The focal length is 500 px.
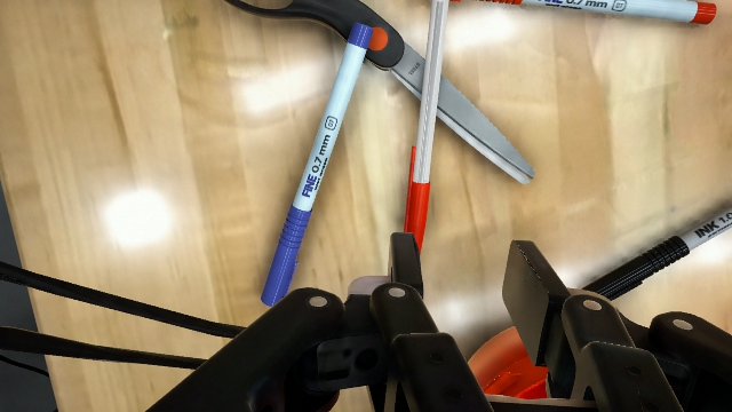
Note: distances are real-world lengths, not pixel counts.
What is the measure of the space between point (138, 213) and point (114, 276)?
1.45 inches

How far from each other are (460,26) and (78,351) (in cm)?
20.4

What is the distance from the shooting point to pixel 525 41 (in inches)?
9.50

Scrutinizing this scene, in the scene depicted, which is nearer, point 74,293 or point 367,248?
point 74,293

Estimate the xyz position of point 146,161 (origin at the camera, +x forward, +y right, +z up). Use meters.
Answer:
(0.252, -0.110, 0.022)

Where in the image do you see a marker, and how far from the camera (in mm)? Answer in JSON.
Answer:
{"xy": [329, 120], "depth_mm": 228}

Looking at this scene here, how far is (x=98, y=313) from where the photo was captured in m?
0.27

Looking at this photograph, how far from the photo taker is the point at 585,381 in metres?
0.10

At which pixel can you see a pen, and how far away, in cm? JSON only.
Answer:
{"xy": [436, 52], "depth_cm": 22.4}

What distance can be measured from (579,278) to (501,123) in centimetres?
9.1

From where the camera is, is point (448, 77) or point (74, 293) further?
point (448, 77)

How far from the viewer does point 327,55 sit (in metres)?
0.24

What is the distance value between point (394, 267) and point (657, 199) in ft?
0.60

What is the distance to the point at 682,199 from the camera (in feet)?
0.83

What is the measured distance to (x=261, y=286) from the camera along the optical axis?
26.4 centimetres

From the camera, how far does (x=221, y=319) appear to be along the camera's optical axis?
10.51 inches

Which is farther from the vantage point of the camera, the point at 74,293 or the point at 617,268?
the point at 617,268

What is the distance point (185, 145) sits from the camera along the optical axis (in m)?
0.25

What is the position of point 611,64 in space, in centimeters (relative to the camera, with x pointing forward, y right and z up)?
(24.3, 11.8, 6.8)
